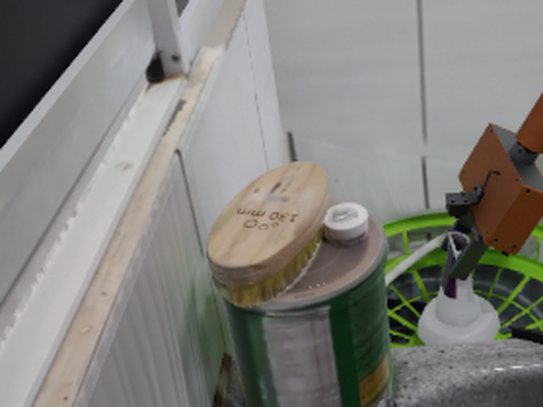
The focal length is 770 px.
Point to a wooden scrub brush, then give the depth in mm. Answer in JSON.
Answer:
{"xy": [292, 217], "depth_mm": 545}

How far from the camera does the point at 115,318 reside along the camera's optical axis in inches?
17.75

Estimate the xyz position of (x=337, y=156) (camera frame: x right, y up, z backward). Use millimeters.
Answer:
(103, 71, -1172)

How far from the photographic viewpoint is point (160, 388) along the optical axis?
525 millimetres

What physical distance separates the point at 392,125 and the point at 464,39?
170mm

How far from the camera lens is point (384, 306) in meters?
0.594

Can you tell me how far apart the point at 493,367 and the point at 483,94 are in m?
0.549

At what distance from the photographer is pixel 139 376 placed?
1.592ft

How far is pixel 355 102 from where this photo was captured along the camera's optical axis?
111.8 centimetres

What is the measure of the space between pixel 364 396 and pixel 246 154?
34.7 cm

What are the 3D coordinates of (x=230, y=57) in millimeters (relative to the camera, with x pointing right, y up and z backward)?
(-41, 153, -809)

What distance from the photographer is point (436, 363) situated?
2.180ft

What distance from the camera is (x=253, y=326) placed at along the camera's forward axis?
1.843 ft

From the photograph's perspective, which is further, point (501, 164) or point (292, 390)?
point (501, 164)

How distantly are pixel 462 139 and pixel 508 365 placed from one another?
54.9 centimetres

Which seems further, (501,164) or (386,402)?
(501,164)

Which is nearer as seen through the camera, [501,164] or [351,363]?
[351,363]

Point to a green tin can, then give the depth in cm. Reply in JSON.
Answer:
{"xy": [341, 279], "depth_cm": 54.8}

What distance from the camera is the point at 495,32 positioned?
1.038 m
